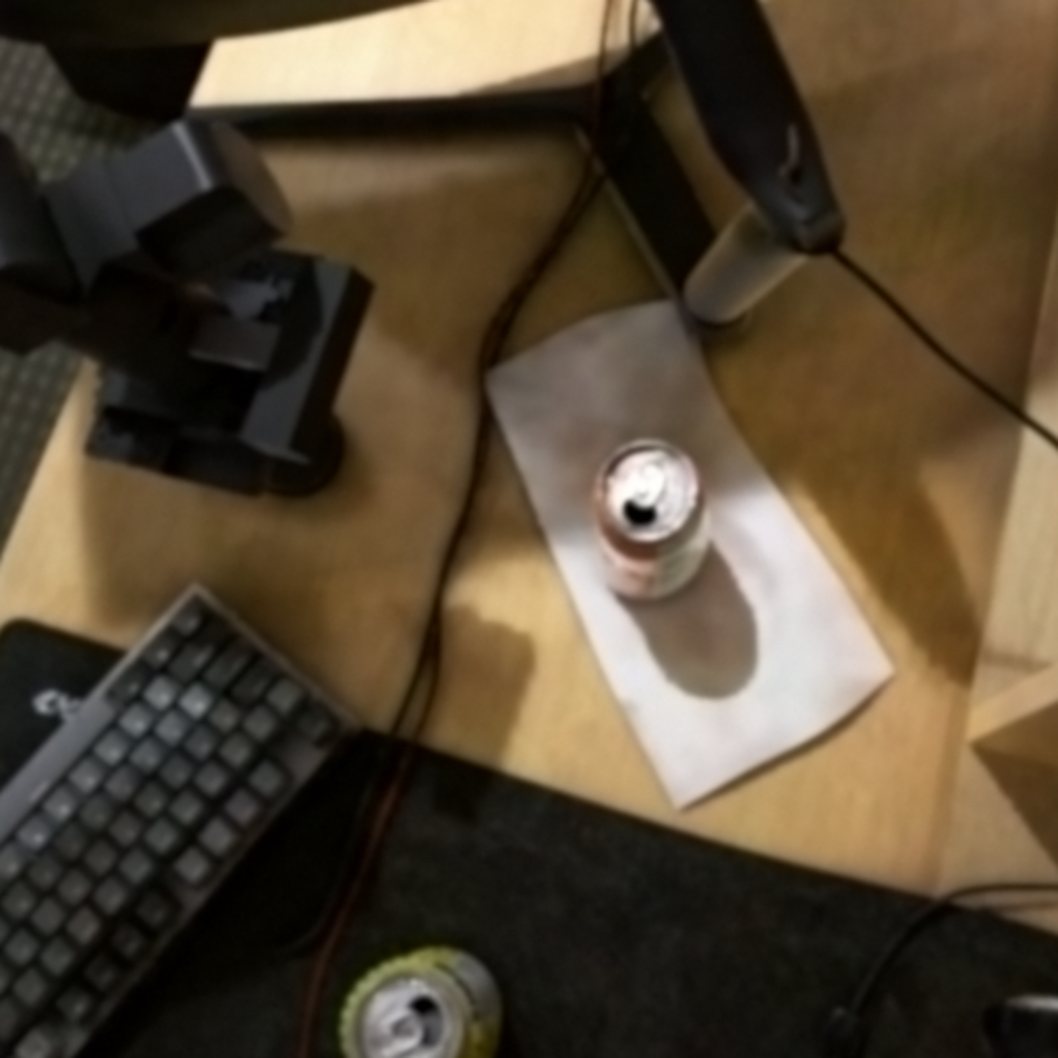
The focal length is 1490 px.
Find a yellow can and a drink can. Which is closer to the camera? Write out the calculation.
Yellow can: at (424, 1044), depth: about 69.9 cm
Drink can: at (652, 486), depth: about 79.5 cm
Comparison: 69.9 < 79.5
Closer to the camera: yellow can
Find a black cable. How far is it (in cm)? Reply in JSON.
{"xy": [872, 287], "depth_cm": 68.9}
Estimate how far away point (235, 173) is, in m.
0.633
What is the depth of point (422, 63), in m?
1.016
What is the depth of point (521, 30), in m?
1.026
